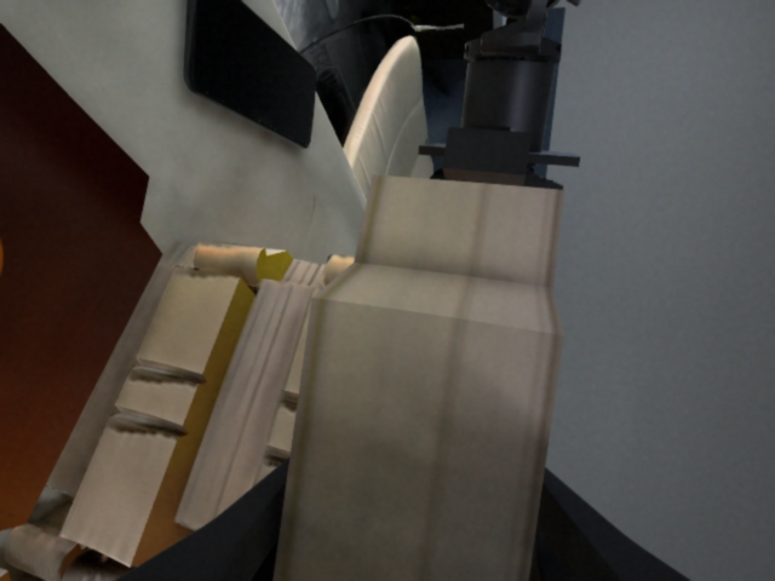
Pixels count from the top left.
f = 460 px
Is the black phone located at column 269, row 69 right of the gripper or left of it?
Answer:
left
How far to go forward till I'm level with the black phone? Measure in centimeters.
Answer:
32.6 centimetres
